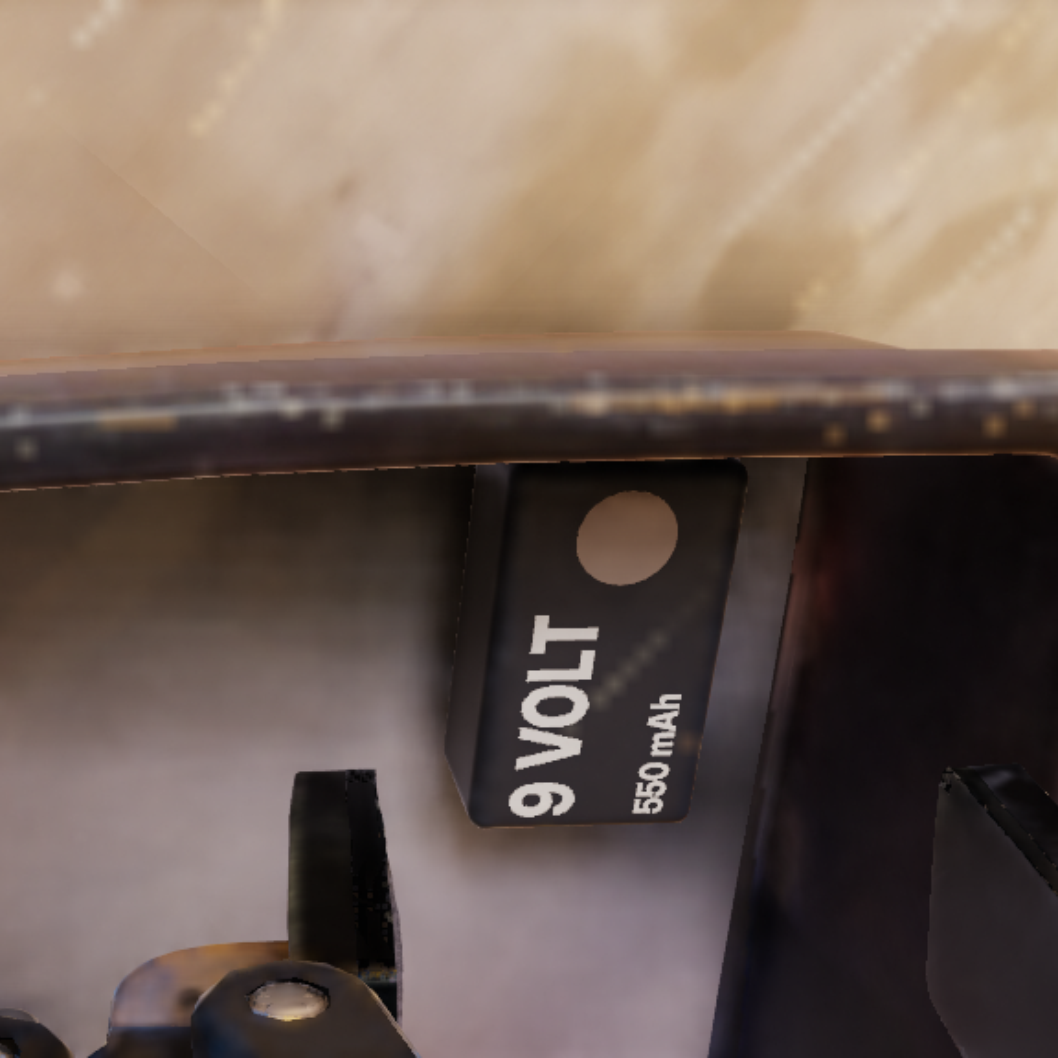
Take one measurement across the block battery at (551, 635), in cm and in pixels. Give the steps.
Actual size: about 2.9 cm
Endpoints: (457, 625), (717, 655)
Size in pixels = sqrt((717 - 457)^2 + (655 - 625)^2) = 262 px
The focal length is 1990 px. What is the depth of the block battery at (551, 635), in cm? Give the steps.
Depth = focal length * actual size / size in pixels = 1990 * 2.9 / 262 = 22.0 cm
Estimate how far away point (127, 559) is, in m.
0.220
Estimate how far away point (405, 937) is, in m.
0.249
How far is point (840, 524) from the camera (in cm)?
23.0
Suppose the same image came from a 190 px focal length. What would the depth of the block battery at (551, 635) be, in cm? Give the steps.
Depth = focal length * actual size / size in pixels = 190 * 2.9 / 262 = 2.1 cm
